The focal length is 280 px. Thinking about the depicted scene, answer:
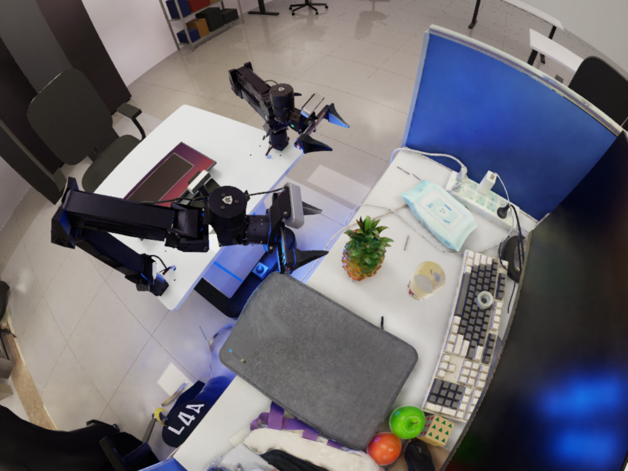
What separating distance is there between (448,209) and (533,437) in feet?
2.073

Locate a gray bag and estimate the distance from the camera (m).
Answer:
[313, 378], 0.585 m

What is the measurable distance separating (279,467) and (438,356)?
0.451 metres

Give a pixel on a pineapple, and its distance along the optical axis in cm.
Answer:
[364,243], 54.6 cm

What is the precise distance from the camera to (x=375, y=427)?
49.6cm

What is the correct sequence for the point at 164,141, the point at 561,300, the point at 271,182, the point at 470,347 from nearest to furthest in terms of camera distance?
1. the point at 561,300
2. the point at 470,347
3. the point at 271,182
4. the point at 164,141

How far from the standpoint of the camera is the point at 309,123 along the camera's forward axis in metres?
0.716

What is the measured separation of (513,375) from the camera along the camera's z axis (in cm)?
34.2

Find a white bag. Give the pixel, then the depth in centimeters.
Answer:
[330,452], 45.9 centimeters

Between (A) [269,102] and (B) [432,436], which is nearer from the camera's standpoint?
(B) [432,436]

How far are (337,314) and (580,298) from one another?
1.690 feet

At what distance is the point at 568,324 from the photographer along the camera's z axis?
0.871 ft

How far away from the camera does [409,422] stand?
48.5 cm

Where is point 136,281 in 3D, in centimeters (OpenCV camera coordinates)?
(-44.3, 11.4, 59.4)

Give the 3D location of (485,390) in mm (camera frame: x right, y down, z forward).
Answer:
(322, 291, 400)

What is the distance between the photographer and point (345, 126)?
0.722 meters

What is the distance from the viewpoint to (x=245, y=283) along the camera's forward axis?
53.04 inches

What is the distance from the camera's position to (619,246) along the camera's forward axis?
0.678ft

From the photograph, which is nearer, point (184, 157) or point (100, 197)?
point (100, 197)

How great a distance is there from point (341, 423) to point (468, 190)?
0.740m
